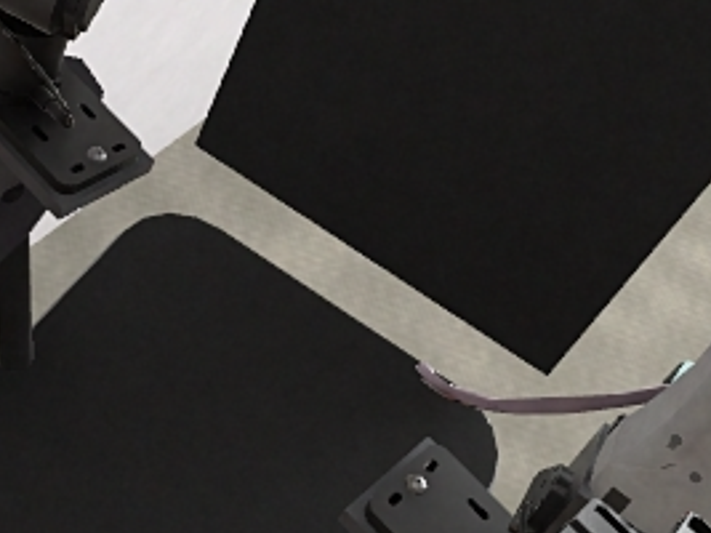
In camera coordinates, the spot at column 11, row 118 has a depth of 83 centimeters.
Looking at the spot at column 51, row 6 and the spot at column 637, row 419, what sits nearer the lens is the spot at column 637, row 419.
The distance from the spot at column 11, row 118 to the spot at column 531, row 491 is 39 centimeters.
